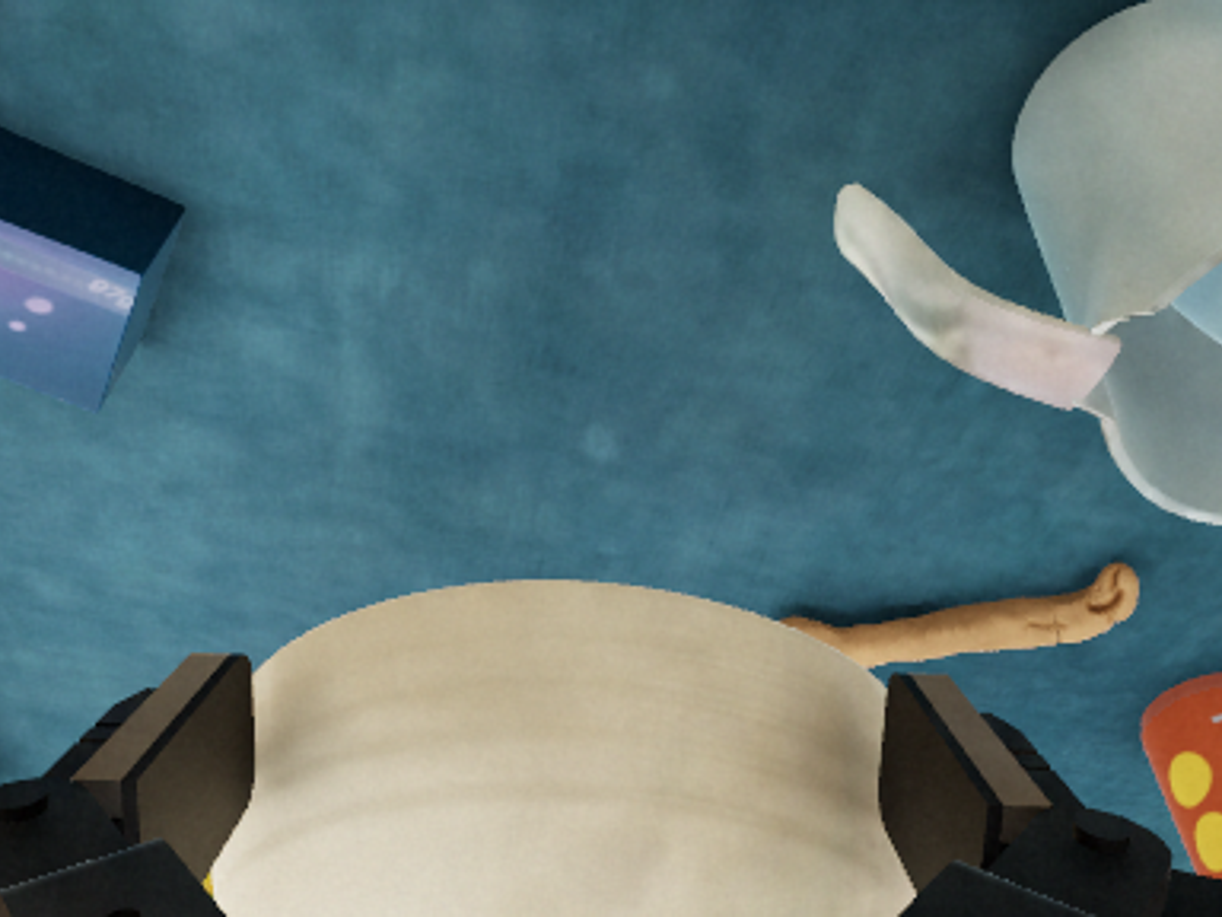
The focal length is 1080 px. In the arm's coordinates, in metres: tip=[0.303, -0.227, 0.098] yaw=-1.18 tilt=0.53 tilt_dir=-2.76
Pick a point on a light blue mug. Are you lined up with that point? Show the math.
Light blue mug: at (1175, 103)
Going straight down, the gripper lands at: (594, 147)
Error right in the picture ≈ 0.115 m
Error up in the picture ≈ 0.040 m
Picture right, in the arm's axes = (cos(yaw), sin(yaw)) = (cos(-1.18), sin(-1.18)) = (0.381, -0.925)
Picture up, in the arm's axes = (-sin(yaw), cos(yaw)) = (0.925, 0.381)
Move = error right × picture right + error up × picture up = 0.115 × (0.381, -0.925) + 0.040 × (0.925, 0.381) = (0.081, -0.091) m
Goal = tip + move = (0.303, -0.227) + (0.081, -0.091) = (0.384, -0.318) m
Distance to move = √(0.081² + (-0.091)²) = 0.122 m
Lined up (within 0.02 m)? 0.122 ≥ 0.02, so no
